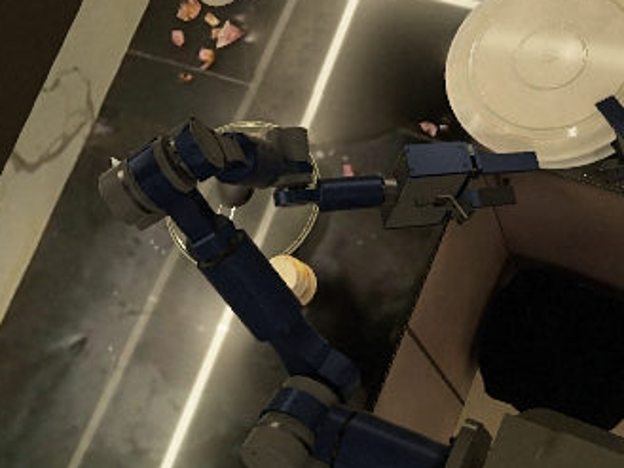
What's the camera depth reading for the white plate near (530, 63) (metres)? 1.64 meters
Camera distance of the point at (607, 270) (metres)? 2.08 meters
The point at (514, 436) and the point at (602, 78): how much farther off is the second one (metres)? 0.42 meters
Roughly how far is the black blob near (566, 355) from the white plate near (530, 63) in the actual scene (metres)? 0.89 meters
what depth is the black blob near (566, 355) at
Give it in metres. 2.36 meters
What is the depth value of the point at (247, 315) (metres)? 1.29 meters
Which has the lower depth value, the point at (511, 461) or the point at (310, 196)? the point at (511, 461)
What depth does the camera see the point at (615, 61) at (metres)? 1.60 meters
